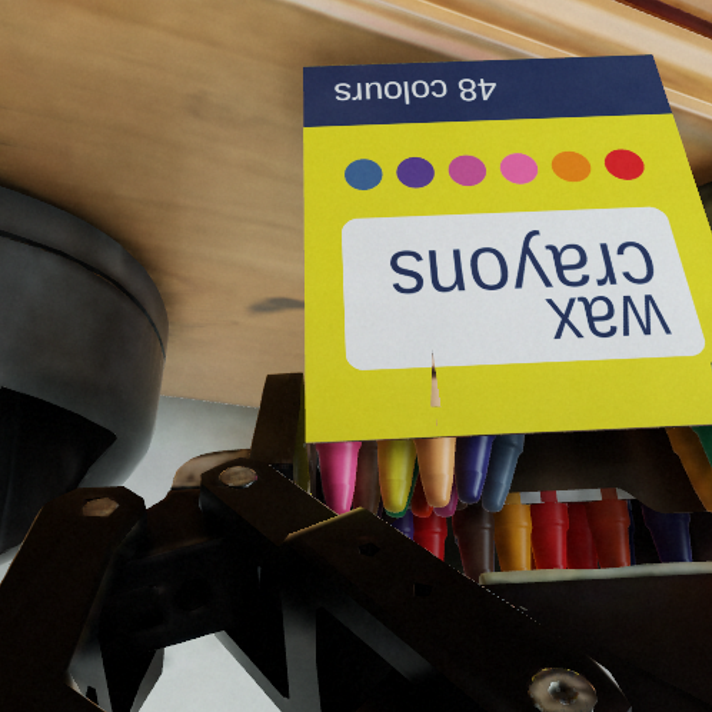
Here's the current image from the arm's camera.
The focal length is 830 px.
(1) Which is more close to camera, the point at (x=615, y=559) or the point at (x=149, y=562)? Return JSON.
Solution: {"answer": "point at (x=149, y=562)"}
(2) How far into the scene is the point at (x=435, y=539), counting from the camera in cm? Return JSON.
Solution: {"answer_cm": 14.1}
(3) How far back from the lens is the point at (x=439, y=342) in cm? Return JSON.
Solution: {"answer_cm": 13.4}
(4) In the actual world, the point at (x=559, y=66) is how far from the point at (x=439, y=342) in cm? Return JSON.
Solution: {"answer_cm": 6.8}
(5) Which is farther away in this picture, the point at (x=559, y=66) or the point at (x=36, y=611)? Return JSON.
Solution: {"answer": "point at (x=559, y=66)"}
